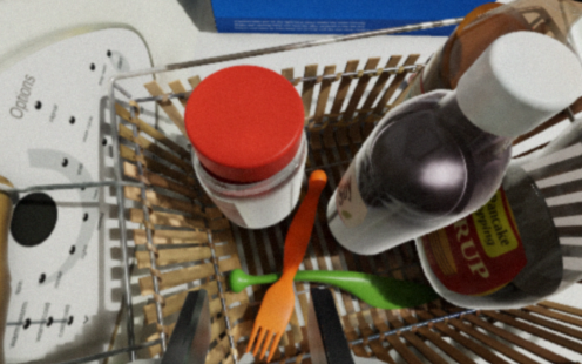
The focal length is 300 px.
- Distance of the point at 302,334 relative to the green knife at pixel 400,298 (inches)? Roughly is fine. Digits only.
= 3
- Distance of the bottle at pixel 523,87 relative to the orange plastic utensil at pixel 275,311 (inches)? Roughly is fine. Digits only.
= 8
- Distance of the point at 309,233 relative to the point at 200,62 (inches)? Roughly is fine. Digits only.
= 6
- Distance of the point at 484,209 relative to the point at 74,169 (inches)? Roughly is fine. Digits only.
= 10
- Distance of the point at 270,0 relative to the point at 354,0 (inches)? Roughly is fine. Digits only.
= 3
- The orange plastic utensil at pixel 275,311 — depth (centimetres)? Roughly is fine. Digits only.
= 22
